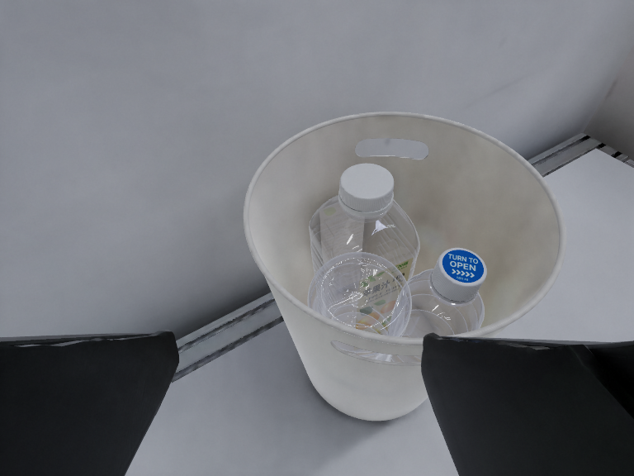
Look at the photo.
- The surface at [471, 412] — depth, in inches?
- 2.9 in
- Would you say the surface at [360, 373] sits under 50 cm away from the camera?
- Yes
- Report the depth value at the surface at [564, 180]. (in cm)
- 56.6 cm
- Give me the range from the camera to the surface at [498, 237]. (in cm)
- 26.9 cm
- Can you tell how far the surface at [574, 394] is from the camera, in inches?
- 1.8 in
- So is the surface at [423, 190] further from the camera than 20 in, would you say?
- No
